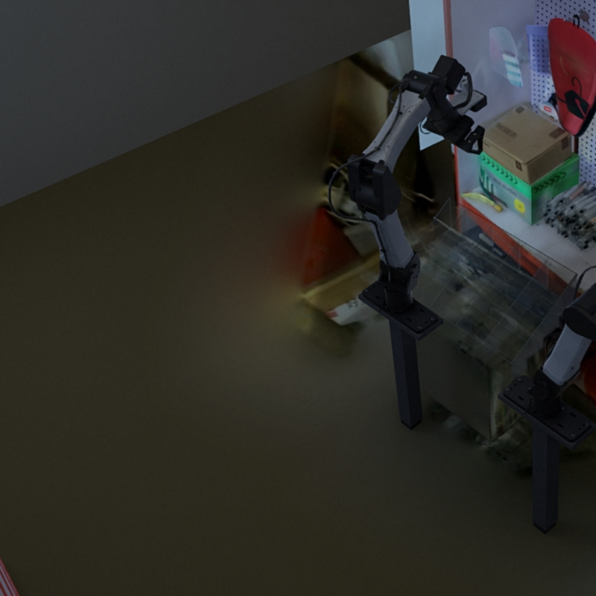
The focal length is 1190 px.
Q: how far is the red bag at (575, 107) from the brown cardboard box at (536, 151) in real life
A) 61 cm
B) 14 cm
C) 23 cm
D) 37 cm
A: B
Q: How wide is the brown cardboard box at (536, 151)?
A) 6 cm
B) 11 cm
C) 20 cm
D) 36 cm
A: C
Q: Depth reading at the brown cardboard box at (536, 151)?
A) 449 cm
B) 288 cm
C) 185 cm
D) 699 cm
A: B
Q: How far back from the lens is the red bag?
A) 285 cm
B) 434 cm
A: A
